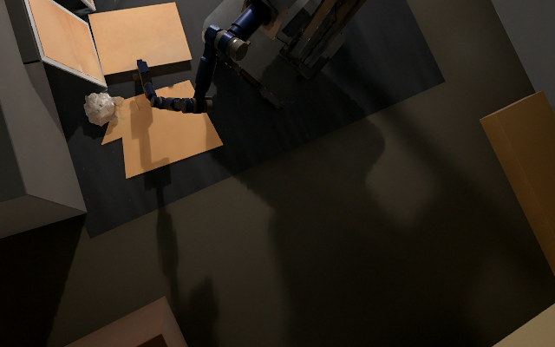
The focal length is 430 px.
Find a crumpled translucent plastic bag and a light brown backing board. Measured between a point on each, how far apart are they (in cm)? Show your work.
Crumpled translucent plastic bag: pixel (105, 111), depth: about 208.2 cm
Light brown backing board: pixel (118, 38), depth: about 219.5 cm
Difference in the image plane: about 38.7 cm
Depth difference = 219.5 - 208.2 = 11.3 cm
Total distance = sqrt(difference in the image plane^2 + depth difference^2) = sqrt(38.7^2 + 11.3^2) = 40.3 cm
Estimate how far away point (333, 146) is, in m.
2.419
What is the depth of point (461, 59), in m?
2.713
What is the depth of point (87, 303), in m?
2.009
